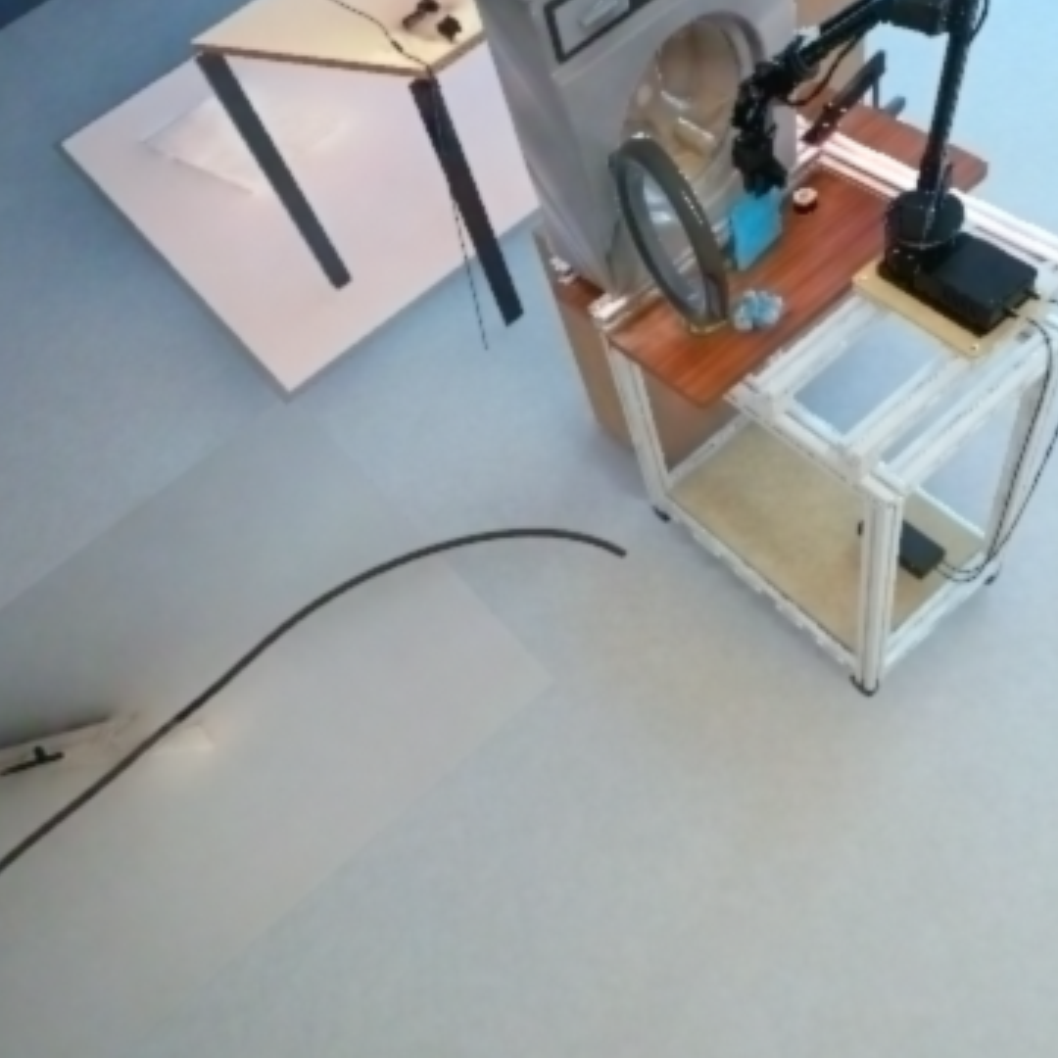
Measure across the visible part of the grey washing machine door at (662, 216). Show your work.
Physical size ≈ 23.7 cm
Opposite edges: (623, 141), (718, 322)
Size in the image = √((718 − 623)² + (322 − 141)²) = 204 px
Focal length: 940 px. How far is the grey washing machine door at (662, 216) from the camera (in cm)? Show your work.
Distance = focal length × physical size ÷ size in the image = 940 × 23.7 ÷ 204 = 109.2 cm
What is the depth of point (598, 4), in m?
1.080
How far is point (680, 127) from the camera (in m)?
1.401
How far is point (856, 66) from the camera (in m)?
1.719
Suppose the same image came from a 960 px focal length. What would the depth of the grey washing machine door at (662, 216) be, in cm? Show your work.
Distance = focal length × physical size ÷ size in the image = 960 × 23.7 ÷ 204 = 111.5 cm
